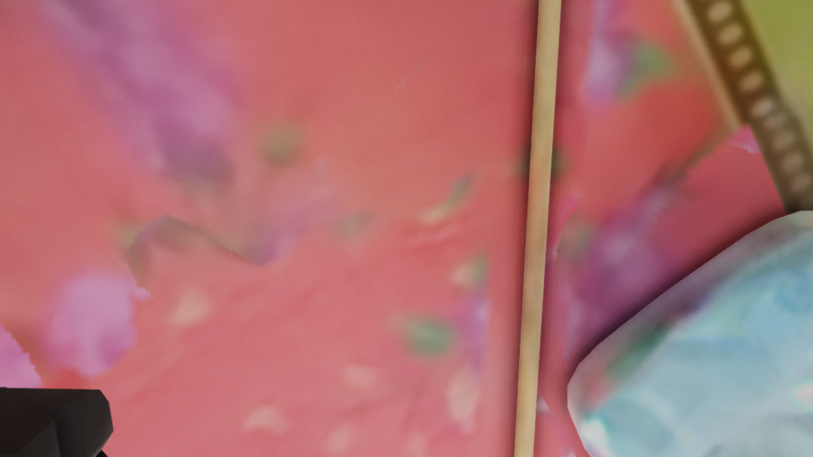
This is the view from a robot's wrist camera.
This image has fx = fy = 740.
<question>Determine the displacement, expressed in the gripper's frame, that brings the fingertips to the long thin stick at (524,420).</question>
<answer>right 3.7 cm, then down 11.1 cm, then forward 23.9 cm</answer>
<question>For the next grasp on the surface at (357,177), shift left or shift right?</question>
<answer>left</answer>
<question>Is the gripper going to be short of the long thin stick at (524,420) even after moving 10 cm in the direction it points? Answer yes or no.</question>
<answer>yes</answer>
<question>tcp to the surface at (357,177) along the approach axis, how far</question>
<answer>24.7 cm</answer>
